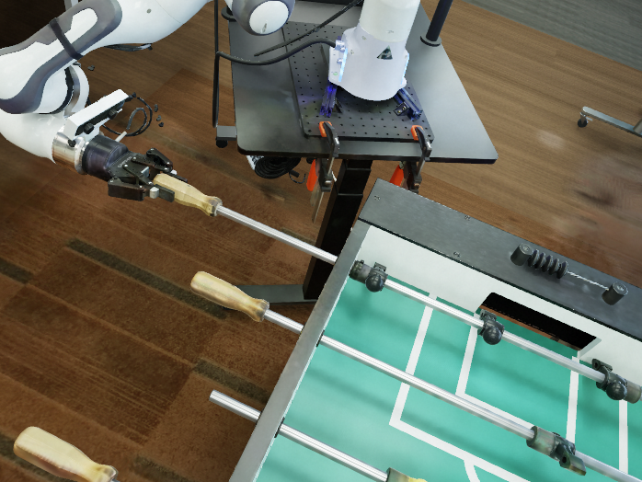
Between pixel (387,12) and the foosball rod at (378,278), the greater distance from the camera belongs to pixel (387,12).
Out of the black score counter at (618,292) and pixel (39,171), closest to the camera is the black score counter at (618,292).
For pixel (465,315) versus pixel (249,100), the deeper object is pixel (249,100).
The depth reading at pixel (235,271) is 71 inches.
